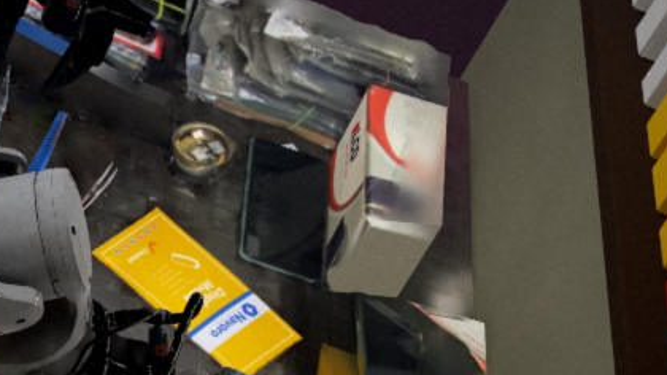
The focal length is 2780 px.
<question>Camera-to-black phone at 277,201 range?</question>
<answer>2.44 m.</answer>
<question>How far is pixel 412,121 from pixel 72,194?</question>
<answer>0.86 m.</answer>
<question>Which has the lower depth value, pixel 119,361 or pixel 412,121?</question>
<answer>Pixel 119,361.</answer>
